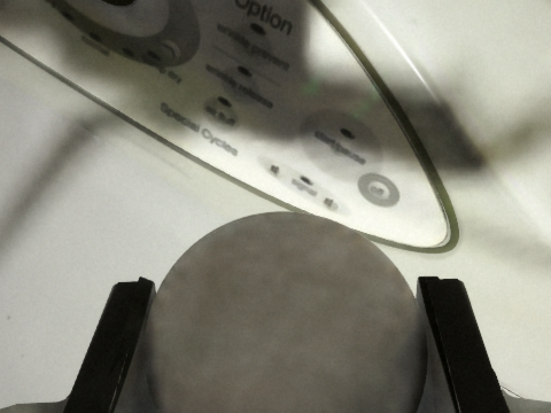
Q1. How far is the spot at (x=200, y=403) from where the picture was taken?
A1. 10.9 cm

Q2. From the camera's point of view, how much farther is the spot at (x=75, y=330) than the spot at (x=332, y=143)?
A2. 6.5 cm

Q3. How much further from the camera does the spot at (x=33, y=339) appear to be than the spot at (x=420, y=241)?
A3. 5.0 cm

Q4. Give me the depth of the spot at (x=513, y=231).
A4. 30.1 cm

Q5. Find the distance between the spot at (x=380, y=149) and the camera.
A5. 30.6 cm

